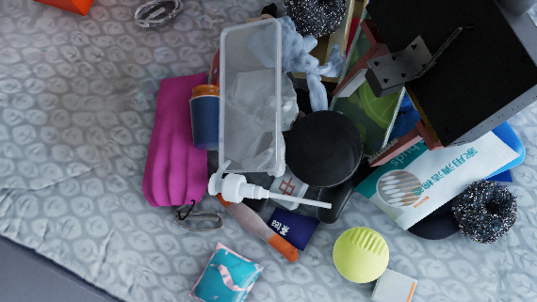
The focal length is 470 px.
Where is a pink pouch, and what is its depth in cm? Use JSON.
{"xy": [175, 163], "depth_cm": 50.3}
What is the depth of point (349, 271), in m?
0.440
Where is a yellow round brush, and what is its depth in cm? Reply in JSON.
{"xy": [353, 249], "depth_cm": 43.9}
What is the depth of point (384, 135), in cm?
46.8
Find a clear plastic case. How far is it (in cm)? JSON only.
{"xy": [251, 42], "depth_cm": 48.1}
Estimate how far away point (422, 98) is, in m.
0.372
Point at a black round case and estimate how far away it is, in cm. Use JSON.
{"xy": [321, 160], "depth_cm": 44.7}
